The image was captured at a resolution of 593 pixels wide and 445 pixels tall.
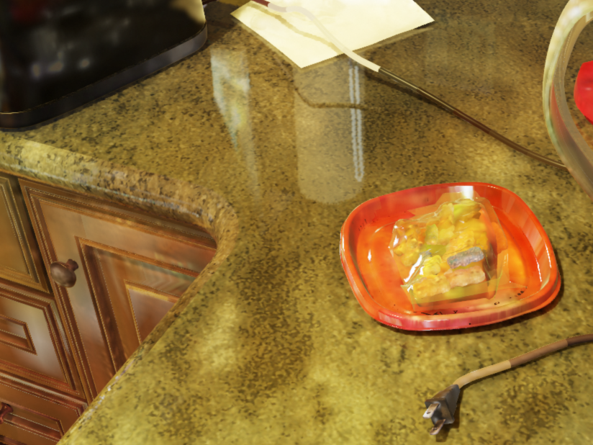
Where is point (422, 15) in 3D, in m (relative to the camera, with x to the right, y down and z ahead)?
(0.131, -0.214, 1.079)

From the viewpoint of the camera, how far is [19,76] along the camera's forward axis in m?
0.940

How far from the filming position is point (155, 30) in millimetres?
1012

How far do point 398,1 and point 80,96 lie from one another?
0.342 metres

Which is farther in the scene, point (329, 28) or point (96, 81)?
point (329, 28)

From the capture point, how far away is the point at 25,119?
3.166 feet

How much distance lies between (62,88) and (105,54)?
5.2cm

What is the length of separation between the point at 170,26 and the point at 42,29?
0.138 m

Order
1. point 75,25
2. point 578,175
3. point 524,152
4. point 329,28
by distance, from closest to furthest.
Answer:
1. point 578,175
2. point 524,152
3. point 75,25
4. point 329,28

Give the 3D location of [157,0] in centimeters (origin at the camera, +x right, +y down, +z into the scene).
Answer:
(-13.0, -20.9, 99.9)

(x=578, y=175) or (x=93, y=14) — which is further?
(x=93, y=14)

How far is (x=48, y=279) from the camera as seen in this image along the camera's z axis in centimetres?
110.1

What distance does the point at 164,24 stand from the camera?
3.335ft

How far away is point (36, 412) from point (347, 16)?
616 mm

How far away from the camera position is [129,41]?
3.268 feet

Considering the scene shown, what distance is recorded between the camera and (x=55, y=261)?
1.036 meters

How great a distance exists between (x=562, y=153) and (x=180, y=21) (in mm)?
476

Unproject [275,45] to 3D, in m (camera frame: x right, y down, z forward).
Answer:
(-0.021, -0.178, 1.060)

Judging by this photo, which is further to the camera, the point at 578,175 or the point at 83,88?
the point at 83,88

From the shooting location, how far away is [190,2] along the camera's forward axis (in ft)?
3.377

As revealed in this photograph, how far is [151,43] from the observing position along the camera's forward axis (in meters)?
1.016

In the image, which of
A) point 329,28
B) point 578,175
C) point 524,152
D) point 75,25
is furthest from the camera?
point 329,28

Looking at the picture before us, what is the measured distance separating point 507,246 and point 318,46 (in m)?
0.373
